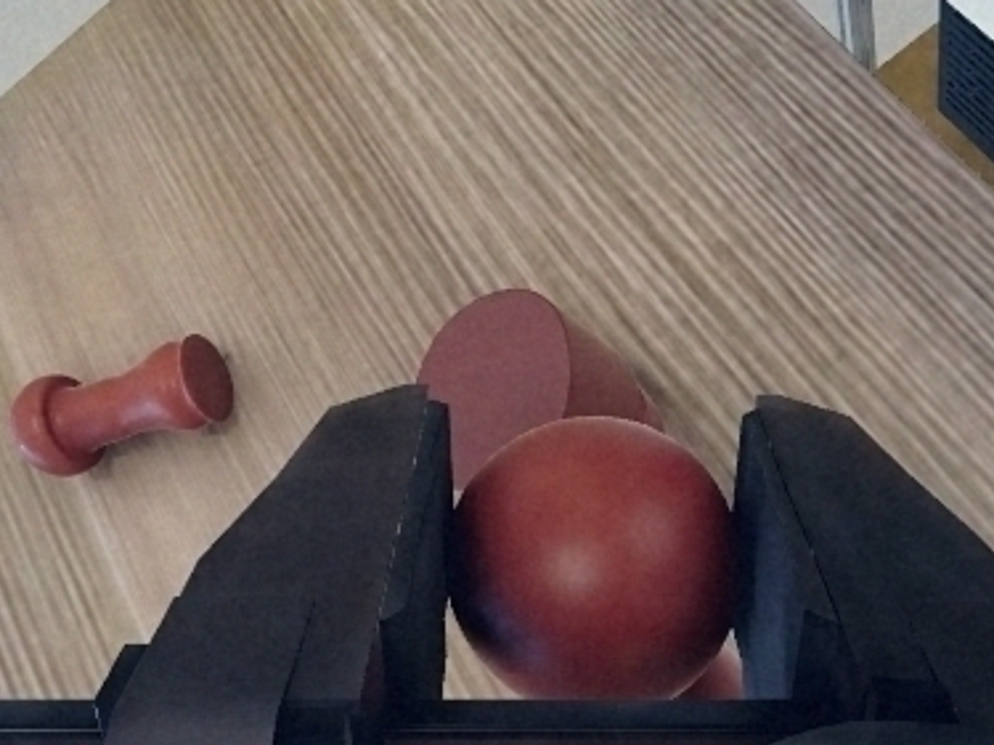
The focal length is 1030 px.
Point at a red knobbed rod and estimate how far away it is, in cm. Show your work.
Position in the image: (67, 446)
Edges: (10, 439), (230, 378)
Apparent span = √((230 − 10)² + (439 − 378)²) = 228 px
Real span ≈ 5.8 cm
Distance from the camera = focal length × real span ÷ apparent span = 1030 × 5.8 ÷ 228 = 26.2 cm
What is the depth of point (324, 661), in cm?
7.1
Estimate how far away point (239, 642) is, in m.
0.071
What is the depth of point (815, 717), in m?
0.077
